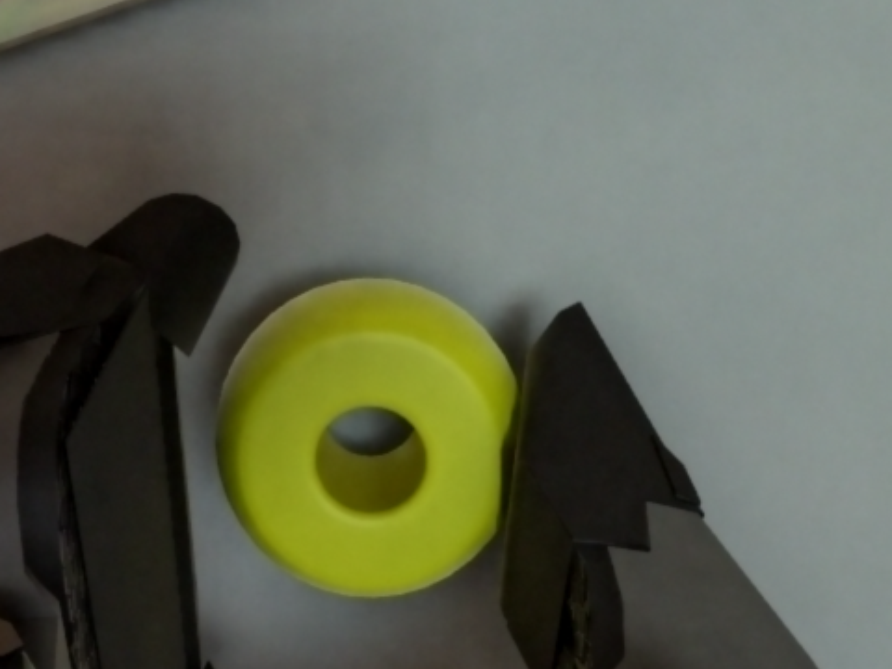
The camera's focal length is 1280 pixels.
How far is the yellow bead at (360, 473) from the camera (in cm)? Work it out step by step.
True size ≈ 2.9 cm
Endpoints: (346, 594), (384, 278)
Size in the image = √((384 − 346)² + (594 − 278)²) = 318 px
Distance = focal length × true size / size in the image = 1280 × 2.9 / 318 = 11.7 cm
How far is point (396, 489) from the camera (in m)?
0.12
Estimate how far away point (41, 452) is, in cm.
8.5
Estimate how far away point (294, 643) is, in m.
0.15
